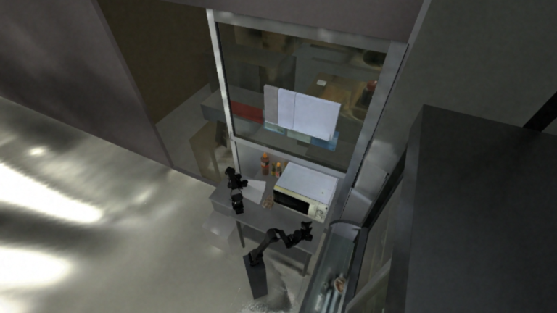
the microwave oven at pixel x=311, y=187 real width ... 0.46 m
